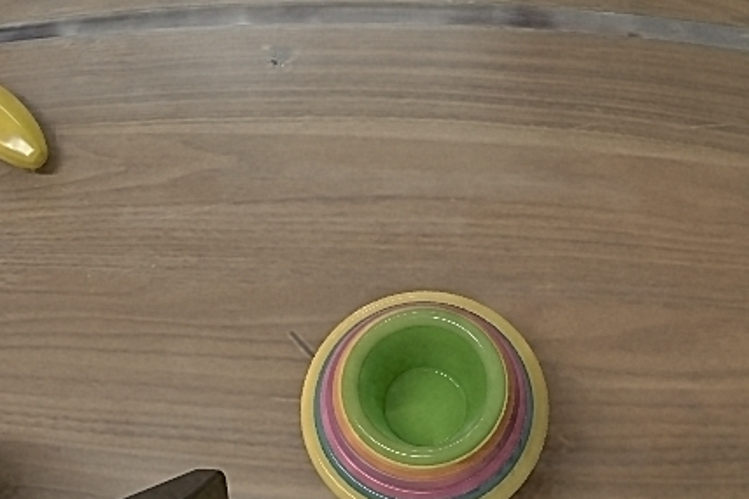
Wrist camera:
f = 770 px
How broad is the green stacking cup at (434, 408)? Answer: roughly 5.1 cm
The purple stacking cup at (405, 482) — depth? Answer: roughly 24.0 cm
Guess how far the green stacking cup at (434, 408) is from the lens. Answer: roughly 26.4 cm
